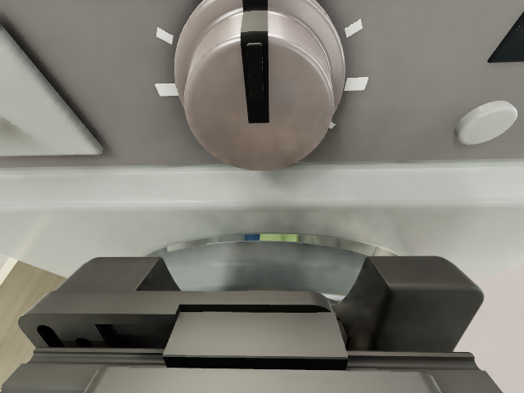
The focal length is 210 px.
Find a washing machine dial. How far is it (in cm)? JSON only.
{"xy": [242, 92], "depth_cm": 5.0}
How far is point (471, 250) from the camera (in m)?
0.134
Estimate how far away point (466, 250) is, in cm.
13.4
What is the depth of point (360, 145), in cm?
8.6
